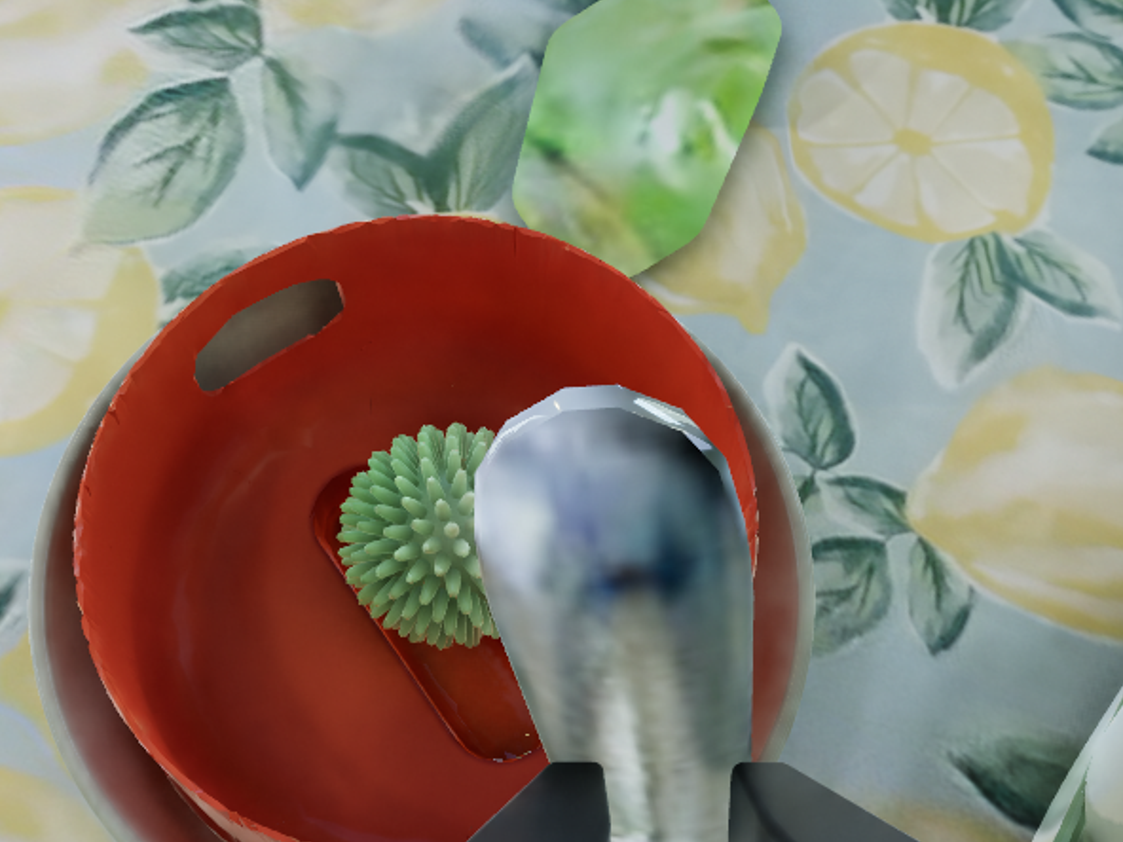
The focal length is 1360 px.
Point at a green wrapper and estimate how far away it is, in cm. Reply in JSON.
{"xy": [659, 165], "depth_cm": 36.1}
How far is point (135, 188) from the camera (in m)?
0.363
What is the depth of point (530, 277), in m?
0.271
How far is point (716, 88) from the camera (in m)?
0.371
